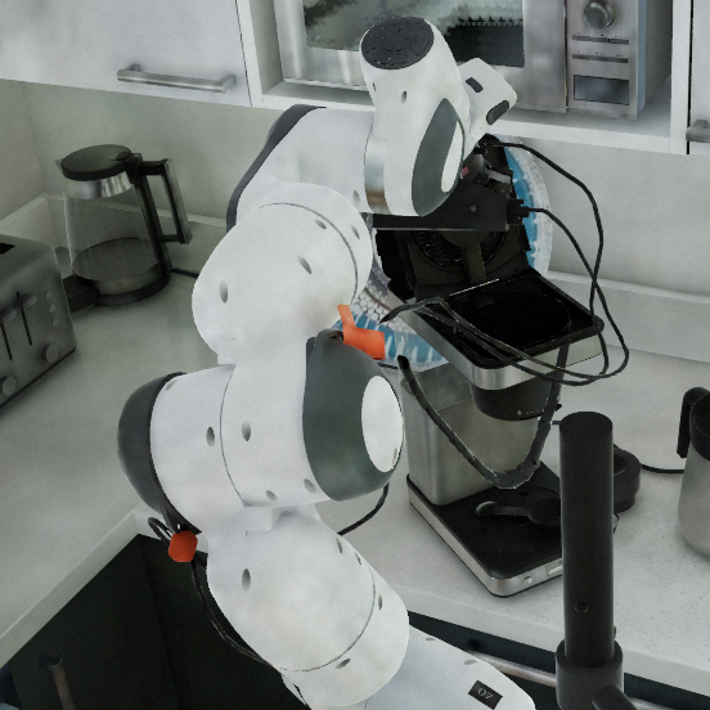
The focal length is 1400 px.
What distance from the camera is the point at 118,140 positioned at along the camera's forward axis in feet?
8.30

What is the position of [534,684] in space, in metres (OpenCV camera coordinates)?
(0.226, 0.416, 1.756)

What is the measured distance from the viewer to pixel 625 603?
1684mm

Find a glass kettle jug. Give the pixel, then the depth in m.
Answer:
(134, 238), 2.440 m

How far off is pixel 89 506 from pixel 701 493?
843mm

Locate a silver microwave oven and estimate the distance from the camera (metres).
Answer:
(607, 59), 1.577 metres

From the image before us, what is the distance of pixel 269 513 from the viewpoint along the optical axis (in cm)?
100.8

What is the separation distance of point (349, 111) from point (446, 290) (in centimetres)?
40.2

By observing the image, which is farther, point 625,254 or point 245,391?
point 625,254

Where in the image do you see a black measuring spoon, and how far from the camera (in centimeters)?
(537, 513), 177.7 centimeters

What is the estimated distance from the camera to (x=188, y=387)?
3.368 ft

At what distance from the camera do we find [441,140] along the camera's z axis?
129.2cm

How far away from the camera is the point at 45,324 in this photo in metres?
2.27

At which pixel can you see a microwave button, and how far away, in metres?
[616,88], 1.590 metres

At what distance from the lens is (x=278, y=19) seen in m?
1.77

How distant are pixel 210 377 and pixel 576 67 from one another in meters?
0.76

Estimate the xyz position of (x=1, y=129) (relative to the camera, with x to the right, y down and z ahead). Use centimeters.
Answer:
(-64.1, -41.0, 255.9)

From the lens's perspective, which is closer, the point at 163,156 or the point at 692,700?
the point at 692,700

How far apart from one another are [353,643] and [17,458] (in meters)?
1.16

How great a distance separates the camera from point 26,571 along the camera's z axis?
186.1 cm

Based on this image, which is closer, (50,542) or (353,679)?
(353,679)
